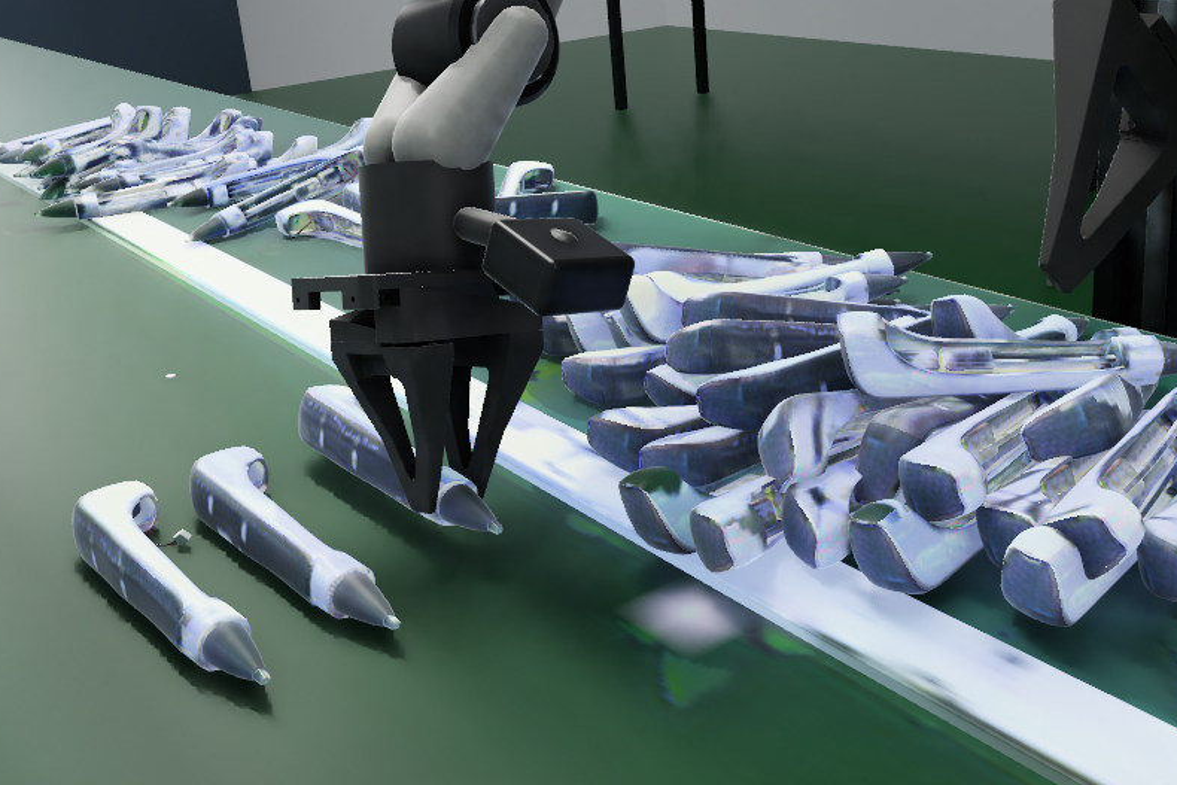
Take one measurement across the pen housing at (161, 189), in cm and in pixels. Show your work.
True size ≈ 16.2 cm
Opposite edges: (61, 217), (248, 166)
Size in the image = √((248 - 61)² + (217 - 166)²) = 194 px
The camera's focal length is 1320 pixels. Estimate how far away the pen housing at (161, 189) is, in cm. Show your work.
Depth = focal length · true size / size in the image = 1320 · 16.2 / 194 = 110.2 cm
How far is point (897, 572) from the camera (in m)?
0.489
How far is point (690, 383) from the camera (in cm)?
64.8
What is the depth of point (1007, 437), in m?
0.569
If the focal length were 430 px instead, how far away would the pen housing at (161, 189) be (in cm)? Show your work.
Depth = focal length · true size / size in the image = 430 · 16.2 / 194 = 35.9 cm
